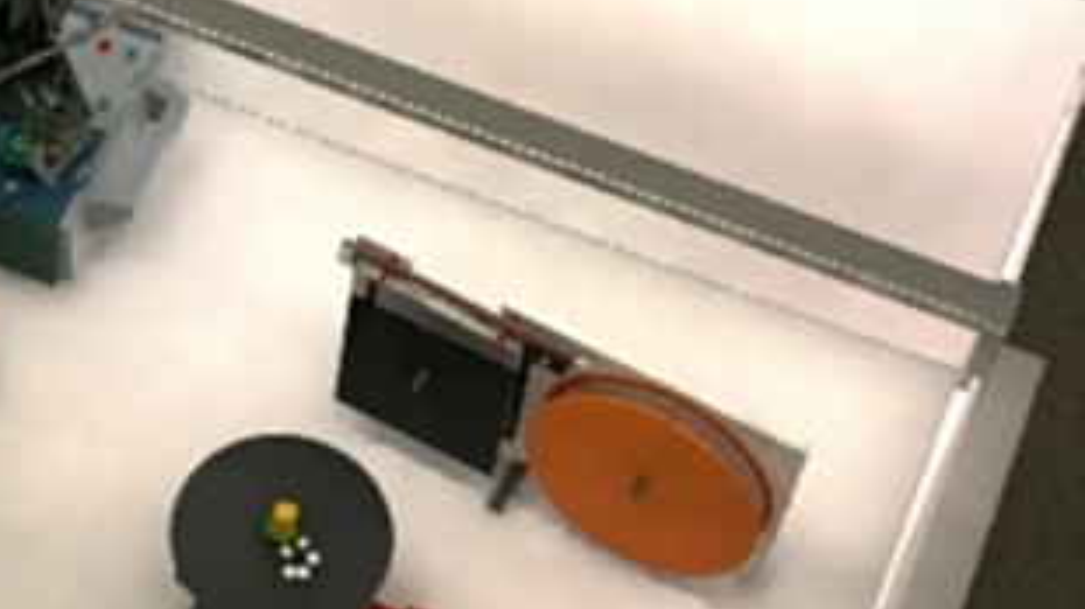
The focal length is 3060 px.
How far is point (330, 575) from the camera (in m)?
2.232
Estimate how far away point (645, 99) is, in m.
2.364
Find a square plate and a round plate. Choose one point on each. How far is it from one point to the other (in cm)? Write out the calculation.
Square plate: pixel (376, 369), depth ≈ 233.5 cm
Round plate: pixel (694, 523), depth ≈ 226.6 cm
Gap across the image ≈ 25.7 cm
Depth gap = 233.5 − 226.6 = 6.9 cm
Distance = √(gap across the image² + depth gap²) = √(25.7² + 6.9²) = 26.6 cm
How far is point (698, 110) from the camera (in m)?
2.348
